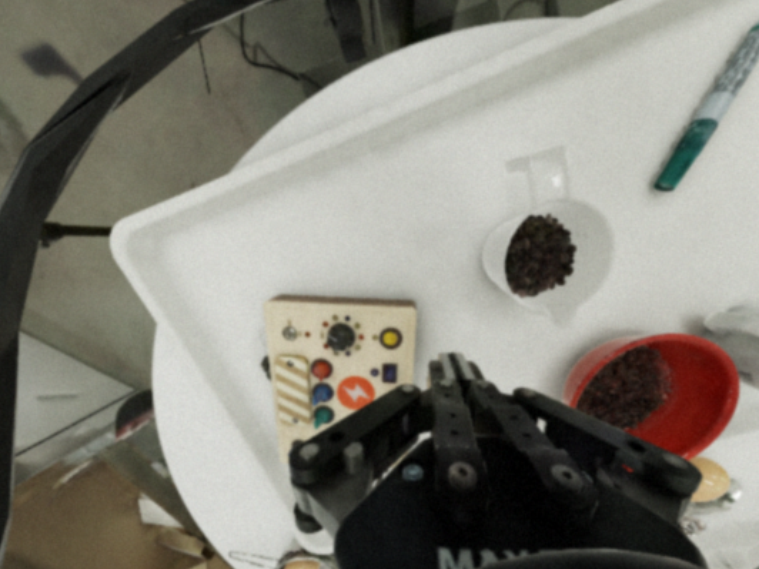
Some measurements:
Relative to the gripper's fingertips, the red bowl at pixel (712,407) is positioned 285 mm right, 86 mm down and 83 mm forward.
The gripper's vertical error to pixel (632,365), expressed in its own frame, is 54 mm down.
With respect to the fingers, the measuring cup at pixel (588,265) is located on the right.
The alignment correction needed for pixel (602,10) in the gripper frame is 120 mm right and 242 mm up.
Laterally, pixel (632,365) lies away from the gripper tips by 220 mm right.
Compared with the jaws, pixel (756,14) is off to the right.
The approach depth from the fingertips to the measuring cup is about 69 mm.
